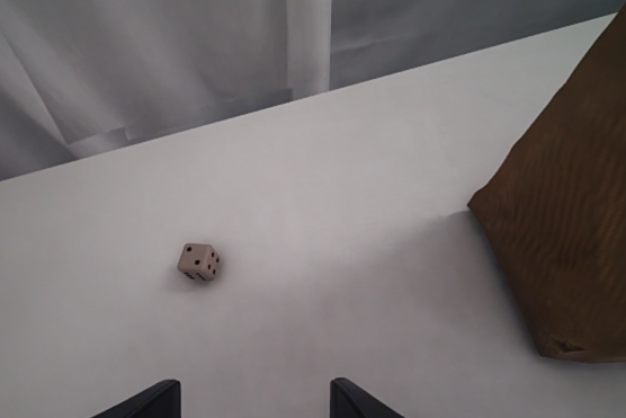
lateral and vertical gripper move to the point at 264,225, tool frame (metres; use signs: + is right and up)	[-0.007, 0.086]
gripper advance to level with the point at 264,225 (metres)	0.189
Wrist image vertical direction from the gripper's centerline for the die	up
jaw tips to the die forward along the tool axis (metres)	0.150
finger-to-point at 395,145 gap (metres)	0.319
